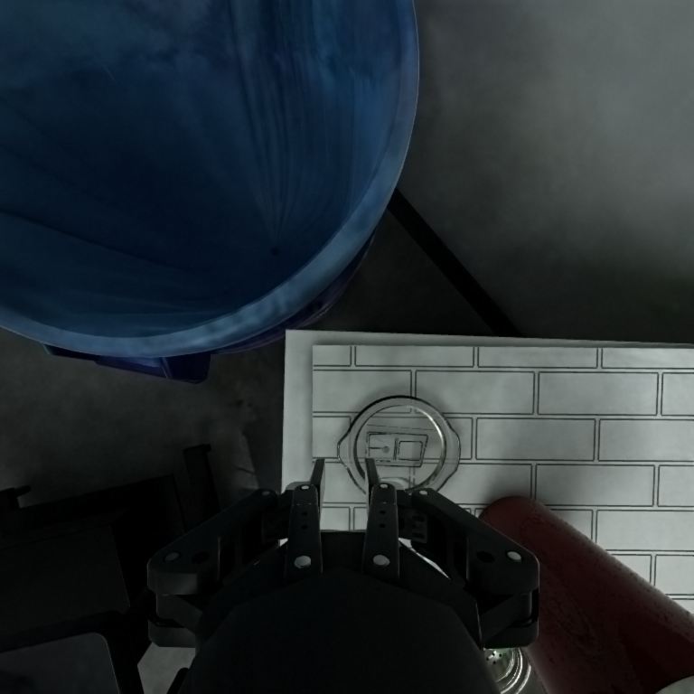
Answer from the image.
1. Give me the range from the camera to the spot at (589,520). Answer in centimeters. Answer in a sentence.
From the viewpoint of this photo, the spot at (589,520) is 24.5 centimeters away.
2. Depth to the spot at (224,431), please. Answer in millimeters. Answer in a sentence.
The spot at (224,431) sits 1136 millimeters from the camera.
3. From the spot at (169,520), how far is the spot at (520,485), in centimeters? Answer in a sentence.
From the spot at (169,520) to the spot at (520,485) it is 119.2 centimeters.
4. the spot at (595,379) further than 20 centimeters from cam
yes
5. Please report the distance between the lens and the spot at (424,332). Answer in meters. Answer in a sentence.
Looking through the camera, the spot at (424,332) is about 1.123 meters away.
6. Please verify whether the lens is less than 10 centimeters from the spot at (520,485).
no
